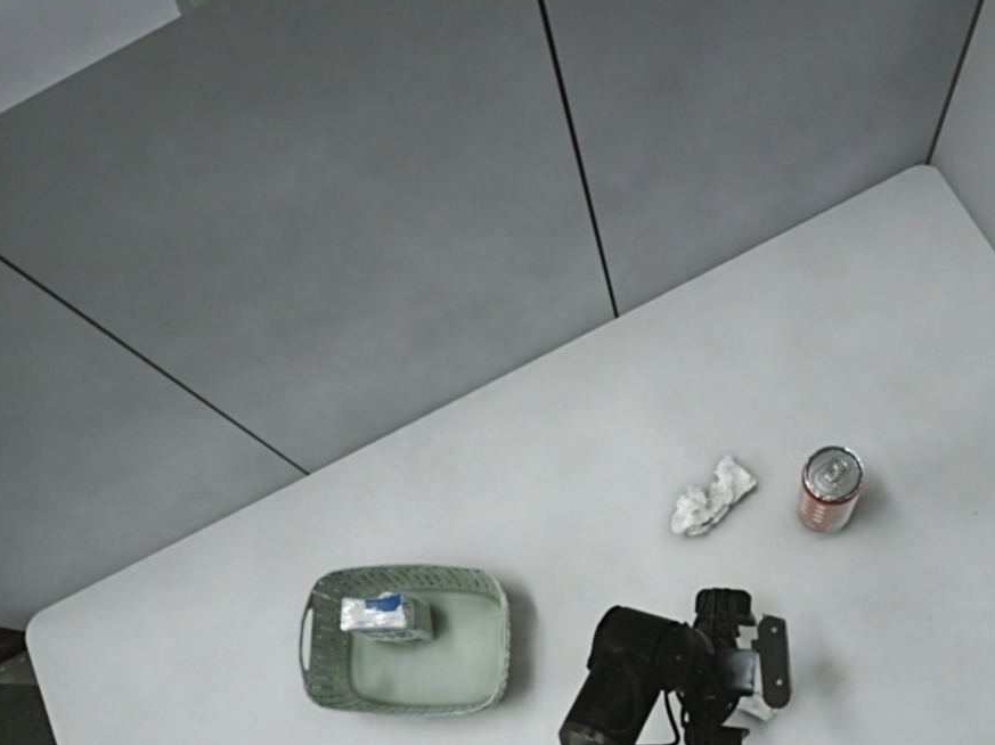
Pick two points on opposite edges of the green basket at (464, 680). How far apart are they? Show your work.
True size: about 16.7 cm
Edge pixels: (403, 563), (403, 717)
Size in the image = 717 - 563 = 154 px
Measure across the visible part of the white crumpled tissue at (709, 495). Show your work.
True size: about 10.1 cm
Edge pixels: (673, 530), (740, 467)
Size in the image = sqrt((740 - 673)^2 + (530 - 467)^2) = 92 px
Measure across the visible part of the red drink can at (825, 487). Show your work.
True size: about 5.5 cm
Edge pixels: (800, 479), (856, 498)
Size in the image = sqrt((856 - 800)^2 + (498 - 479)^2) = 59 px
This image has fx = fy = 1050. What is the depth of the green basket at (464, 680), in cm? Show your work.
Depth = focal length * true size / size in the image = 1050 * 16.7 / 154 = 113.9 cm
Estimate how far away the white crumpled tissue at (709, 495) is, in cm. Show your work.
Depth = focal length * true size / size in the image = 1050 * 10.1 / 92 = 115.3 cm
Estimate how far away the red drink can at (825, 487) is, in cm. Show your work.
Depth = focal length * true size / size in the image = 1050 * 5.5 / 59 = 97.9 cm
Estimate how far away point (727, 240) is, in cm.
115.9
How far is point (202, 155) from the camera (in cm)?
70.1
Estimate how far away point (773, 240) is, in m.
1.200
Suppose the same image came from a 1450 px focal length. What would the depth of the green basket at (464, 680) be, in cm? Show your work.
Depth = focal length * true size / size in the image = 1450 * 16.7 / 154 = 157.2 cm
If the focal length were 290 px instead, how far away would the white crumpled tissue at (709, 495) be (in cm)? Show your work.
Depth = focal length * true size / size in the image = 290 * 10.1 / 92 = 31.8 cm
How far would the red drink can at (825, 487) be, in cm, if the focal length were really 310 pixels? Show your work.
Depth = focal length * true size / size in the image = 310 * 5.5 / 59 = 28.9 cm
